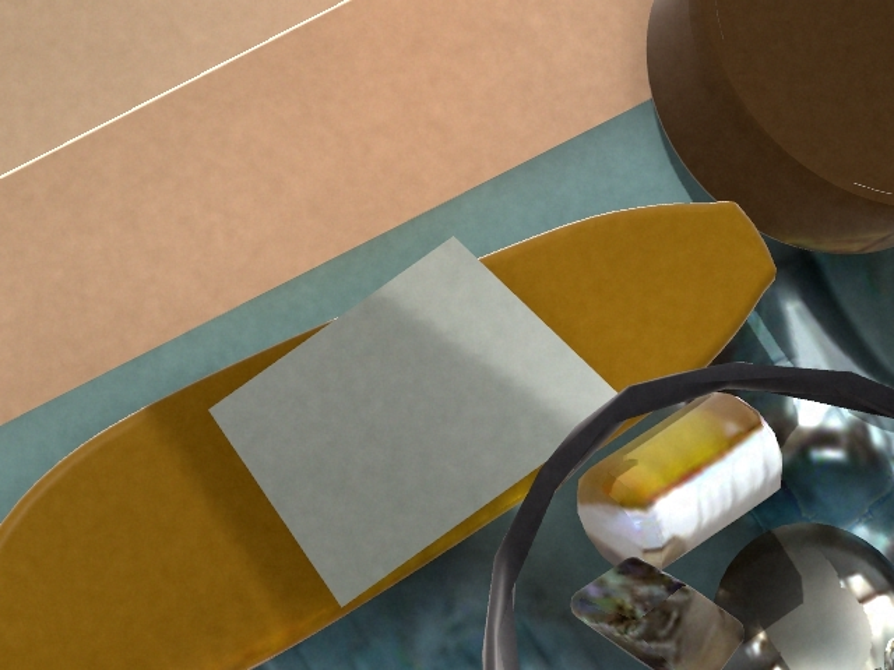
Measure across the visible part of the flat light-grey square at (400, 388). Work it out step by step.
Real size ≈ 5.9 cm
Edges: (345, 312), (483, 505)
Apparent size = sqrt((483 - 345)^2 + (505 - 312)^2) = 237 px
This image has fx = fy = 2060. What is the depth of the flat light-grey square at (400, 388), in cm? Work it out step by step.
Distance from the camera = focal length * real size / apparent size = 2060 * 5.9 / 237 = 51.3 cm
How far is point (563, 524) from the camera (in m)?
0.560
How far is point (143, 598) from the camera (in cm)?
48.3
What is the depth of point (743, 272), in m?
0.564
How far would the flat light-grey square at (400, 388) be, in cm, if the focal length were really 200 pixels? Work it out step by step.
Distance from the camera = focal length * real size / apparent size = 200 * 5.9 / 237 = 5.0 cm
